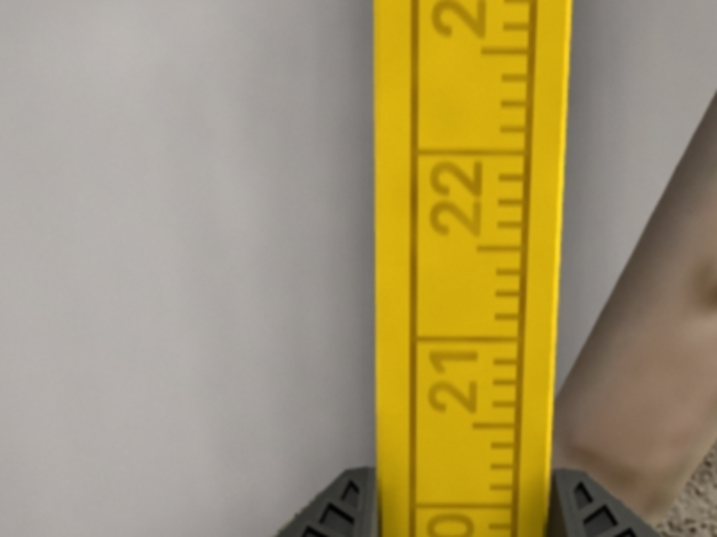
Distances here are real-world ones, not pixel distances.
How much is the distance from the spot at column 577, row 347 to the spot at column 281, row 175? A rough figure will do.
6 cm.
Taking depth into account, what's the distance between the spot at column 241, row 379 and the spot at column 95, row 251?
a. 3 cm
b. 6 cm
a
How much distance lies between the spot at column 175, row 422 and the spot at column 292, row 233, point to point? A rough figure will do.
4 cm.
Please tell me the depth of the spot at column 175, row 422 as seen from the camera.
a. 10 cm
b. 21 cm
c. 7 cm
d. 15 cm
d
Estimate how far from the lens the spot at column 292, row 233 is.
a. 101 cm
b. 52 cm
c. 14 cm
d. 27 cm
c
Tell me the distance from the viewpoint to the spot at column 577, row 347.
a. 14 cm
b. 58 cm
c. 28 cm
a
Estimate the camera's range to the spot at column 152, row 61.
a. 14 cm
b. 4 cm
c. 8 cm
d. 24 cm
a
